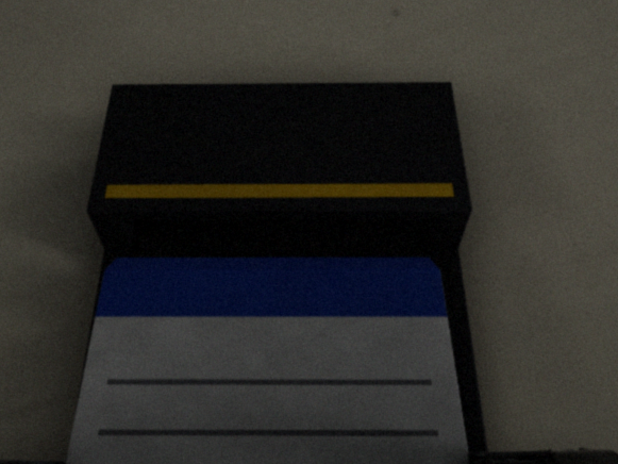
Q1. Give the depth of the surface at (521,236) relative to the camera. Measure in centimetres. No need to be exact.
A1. Roughly 15 centimetres.

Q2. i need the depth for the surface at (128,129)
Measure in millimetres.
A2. 137 millimetres or so.

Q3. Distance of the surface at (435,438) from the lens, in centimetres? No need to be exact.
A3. 10 centimetres.

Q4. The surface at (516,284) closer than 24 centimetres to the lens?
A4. yes

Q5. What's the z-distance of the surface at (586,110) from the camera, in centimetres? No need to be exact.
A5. Its depth is about 17 centimetres.

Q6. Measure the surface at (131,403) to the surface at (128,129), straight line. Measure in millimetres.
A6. Around 56 millimetres, point to point.

